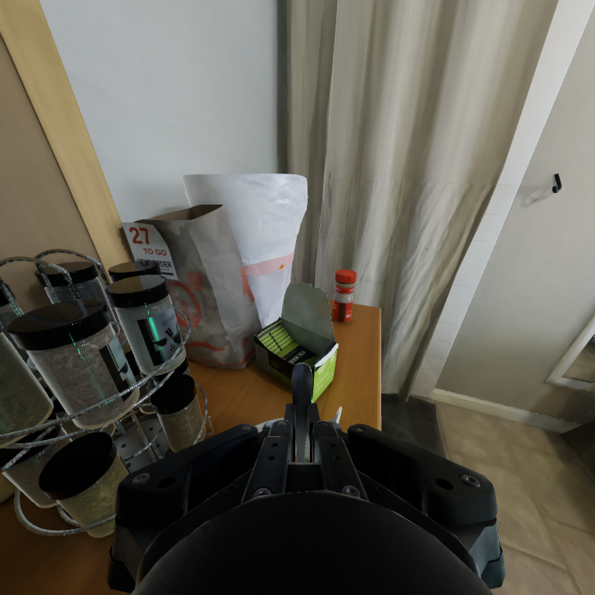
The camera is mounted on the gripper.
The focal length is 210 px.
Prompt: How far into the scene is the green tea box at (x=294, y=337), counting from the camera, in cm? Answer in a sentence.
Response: Looking through the camera, the green tea box at (x=294, y=337) is about 41.9 cm away.

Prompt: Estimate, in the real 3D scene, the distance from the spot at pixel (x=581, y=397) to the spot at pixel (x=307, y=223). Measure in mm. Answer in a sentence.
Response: The spot at pixel (x=581, y=397) and the spot at pixel (x=307, y=223) sit about 1673 mm from each other.

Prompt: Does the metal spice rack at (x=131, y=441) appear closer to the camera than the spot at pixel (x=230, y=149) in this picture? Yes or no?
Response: Yes

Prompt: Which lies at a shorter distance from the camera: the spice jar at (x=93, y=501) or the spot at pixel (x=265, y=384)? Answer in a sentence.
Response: Measured from the camera, the closer of the spice jar at (x=93, y=501) and the spot at pixel (x=265, y=384) is the spice jar at (x=93, y=501).

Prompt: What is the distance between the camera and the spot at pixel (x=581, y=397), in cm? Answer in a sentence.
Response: The range from the camera to the spot at pixel (x=581, y=397) is 111.2 cm.

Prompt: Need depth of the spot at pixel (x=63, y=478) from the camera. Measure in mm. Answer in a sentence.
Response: The spot at pixel (x=63, y=478) sits 166 mm from the camera.

